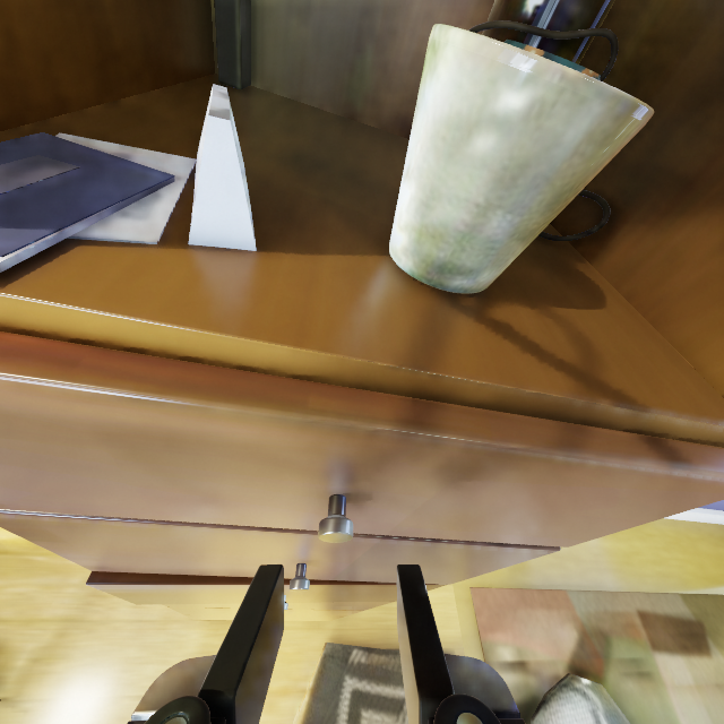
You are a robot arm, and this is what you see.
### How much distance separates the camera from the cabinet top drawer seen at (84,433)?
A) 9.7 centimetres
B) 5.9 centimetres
A) 9.7 centimetres

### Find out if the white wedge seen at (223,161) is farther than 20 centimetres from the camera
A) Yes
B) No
B) No

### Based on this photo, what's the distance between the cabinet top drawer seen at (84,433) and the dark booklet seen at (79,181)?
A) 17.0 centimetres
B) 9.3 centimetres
B) 9.3 centimetres

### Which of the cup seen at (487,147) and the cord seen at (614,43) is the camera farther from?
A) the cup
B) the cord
B) the cord

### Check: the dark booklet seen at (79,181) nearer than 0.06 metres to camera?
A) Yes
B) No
B) No

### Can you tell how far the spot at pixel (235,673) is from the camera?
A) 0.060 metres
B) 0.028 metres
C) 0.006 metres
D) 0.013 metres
A) 0.060 metres

